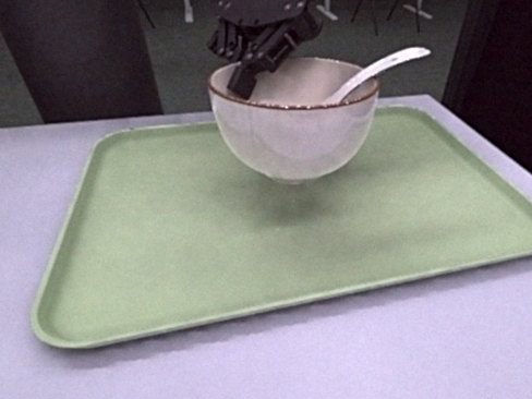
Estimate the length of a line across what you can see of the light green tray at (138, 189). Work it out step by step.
Physical size ≈ 38.5 cm
Edges: (52, 250), (483, 160)
Apparent size = √((483 - 52)² + (250 - 160)²) = 440 px
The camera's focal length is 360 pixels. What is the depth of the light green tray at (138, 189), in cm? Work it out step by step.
Depth = focal length · physical size / apparent size = 360 · 38.5 / 440 = 31.5 cm
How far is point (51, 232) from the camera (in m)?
0.285
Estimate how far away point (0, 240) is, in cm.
27.7
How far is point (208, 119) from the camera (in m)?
0.446
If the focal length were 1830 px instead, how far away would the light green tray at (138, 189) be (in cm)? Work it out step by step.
Depth = focal length · physical size / apparent size = 1830 · 38.5 / 440 = 160.1 cm
